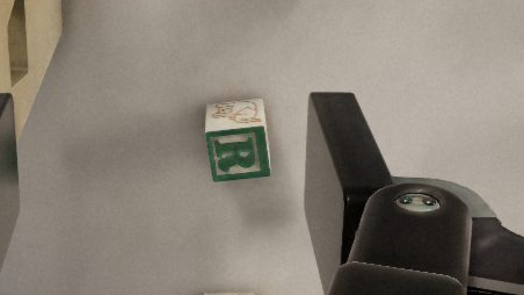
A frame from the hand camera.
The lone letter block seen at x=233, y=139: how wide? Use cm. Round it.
3
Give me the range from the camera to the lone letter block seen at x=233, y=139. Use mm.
479
